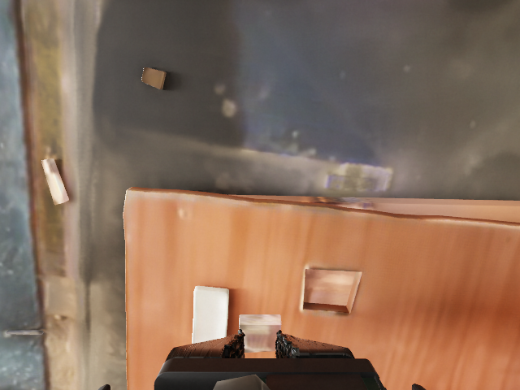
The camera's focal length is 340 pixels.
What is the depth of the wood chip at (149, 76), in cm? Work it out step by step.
Actual span ≈ 1.3 cm
Edges: (142, 75), (163, 80)
Span in pixels = √((163 - 142)² + (80 - 75)²) = 22 px
Distance from the camera = focal length · actual span / span in pixels = 340 · 1.3 / 22 = 20.1 cm
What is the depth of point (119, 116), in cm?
21.5
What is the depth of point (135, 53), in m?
0.205
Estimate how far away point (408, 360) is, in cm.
23.8
